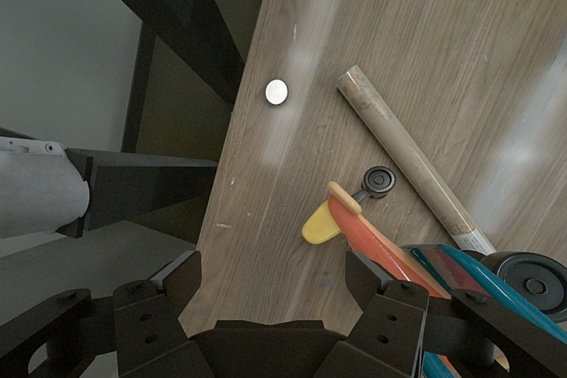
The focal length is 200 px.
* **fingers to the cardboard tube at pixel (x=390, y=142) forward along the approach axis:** 200 millimetres
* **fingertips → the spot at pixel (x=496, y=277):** 163 millimetres
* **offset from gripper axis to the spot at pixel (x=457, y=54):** Right by 286 millimetres / up by 247 millimetres
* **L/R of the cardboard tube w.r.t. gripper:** Right
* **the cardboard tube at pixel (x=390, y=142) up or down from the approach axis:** Up
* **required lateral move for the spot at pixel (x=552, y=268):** Right
